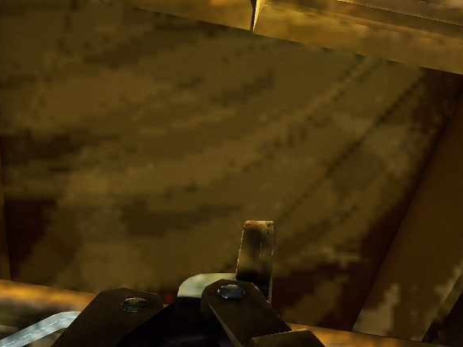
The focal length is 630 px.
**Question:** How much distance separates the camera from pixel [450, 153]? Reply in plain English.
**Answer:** Estimated at 414 mm.

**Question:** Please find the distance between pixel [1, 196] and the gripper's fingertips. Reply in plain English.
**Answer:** Approximately 380 mm.

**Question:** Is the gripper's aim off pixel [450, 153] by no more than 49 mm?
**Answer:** No

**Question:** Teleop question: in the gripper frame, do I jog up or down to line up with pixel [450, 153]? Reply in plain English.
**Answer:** Shift down.

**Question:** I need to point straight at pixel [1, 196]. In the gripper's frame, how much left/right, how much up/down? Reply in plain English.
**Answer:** Shift 232 mm left and 90 mm down.

